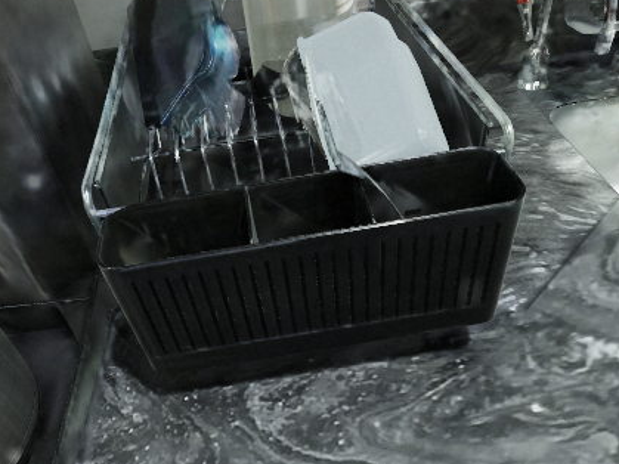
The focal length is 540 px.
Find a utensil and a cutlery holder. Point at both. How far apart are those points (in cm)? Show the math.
Utensil: at (343, 166), depth ≈ 32.3 cm
Cutlery holder: at (265, 277), depth ≈ 32.4 cm
Offset in the image plane ≈ 8.2 cm
Depth offset = 32.4 − 32.3 = 0.1 cm
Straight-line distance = √(offset in the image plane² + depth offset²) = √(8.2² + 0.1²) = 8.2 cm
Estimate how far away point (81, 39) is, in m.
0.490
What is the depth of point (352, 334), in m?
0.374
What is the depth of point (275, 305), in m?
0.343
